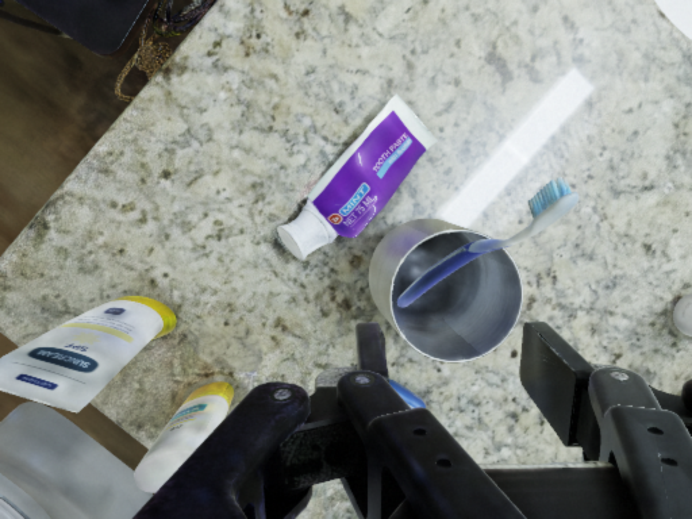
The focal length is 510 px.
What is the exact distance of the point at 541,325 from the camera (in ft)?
0.52

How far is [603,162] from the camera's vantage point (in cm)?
40.0

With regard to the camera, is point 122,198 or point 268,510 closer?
point 268,510

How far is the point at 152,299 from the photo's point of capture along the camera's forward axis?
15.38 inches

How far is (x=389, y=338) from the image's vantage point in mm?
407

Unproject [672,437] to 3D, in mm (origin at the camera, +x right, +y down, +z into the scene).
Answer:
(57, 31, 88)

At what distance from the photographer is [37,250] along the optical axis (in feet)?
1.27

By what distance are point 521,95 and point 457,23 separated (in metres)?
0.07

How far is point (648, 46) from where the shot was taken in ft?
1.28

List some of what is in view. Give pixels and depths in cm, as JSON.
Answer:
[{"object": "purple toothpaste", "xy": [348, 212], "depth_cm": 38.2}, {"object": "white lotion tube", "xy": [84, 364], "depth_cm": 27.5}, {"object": "toothbrush", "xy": [558, 192], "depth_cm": 22.9}]

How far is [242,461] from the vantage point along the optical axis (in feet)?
0.30

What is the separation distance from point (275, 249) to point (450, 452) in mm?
321

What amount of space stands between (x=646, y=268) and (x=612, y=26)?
0.19 metres

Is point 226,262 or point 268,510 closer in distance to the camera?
point 268,510

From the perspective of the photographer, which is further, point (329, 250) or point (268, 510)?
point (329, 250)

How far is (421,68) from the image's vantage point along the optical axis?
386mm

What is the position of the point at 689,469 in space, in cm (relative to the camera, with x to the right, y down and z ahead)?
(5.4, 3.3, 8.0)

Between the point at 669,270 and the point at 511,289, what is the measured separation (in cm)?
19.0
